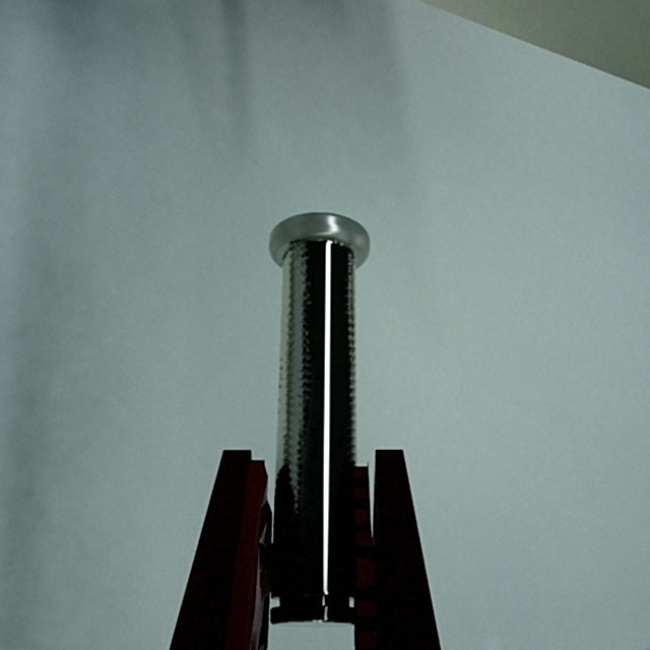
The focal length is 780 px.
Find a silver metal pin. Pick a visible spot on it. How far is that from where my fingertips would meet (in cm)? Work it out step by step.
Where the fingertips would meet: pixel (314, 509), depth ≈ 11.4 cm
Silver metal pin: pixel (328, 241), depth ≈ 12.1 cm
Ahead = object depth - fingertip depth = 12.1 - 11.4 = 0.7 cm
Right of the fingertips ≈ 0.2 cm
Down from the fingertips ≈ -4.0 cm
Straight-line distance = √(ahead² + right² + down²) = √(0.7² + 0.2² + (-4.0)²) = 4.1 cm
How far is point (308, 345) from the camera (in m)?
0.11
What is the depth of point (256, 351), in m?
0.39
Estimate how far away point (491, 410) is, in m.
0.46
